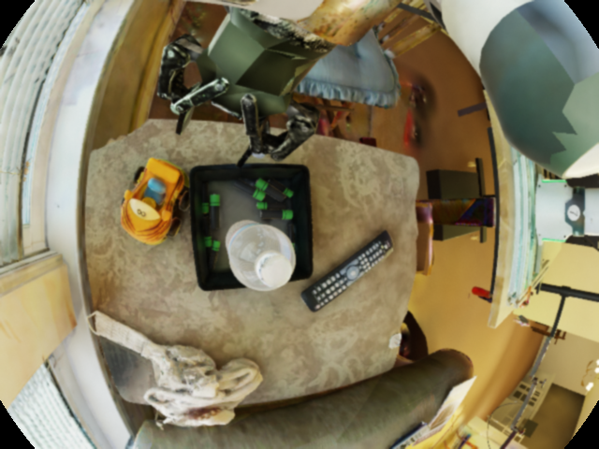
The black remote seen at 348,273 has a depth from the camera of 0.41 m.
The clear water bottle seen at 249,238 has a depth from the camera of 0.20 m.
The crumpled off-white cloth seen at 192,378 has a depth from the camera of 0.28 m.
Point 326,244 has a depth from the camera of 0.42 m.
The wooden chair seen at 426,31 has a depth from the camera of 0.44 m.
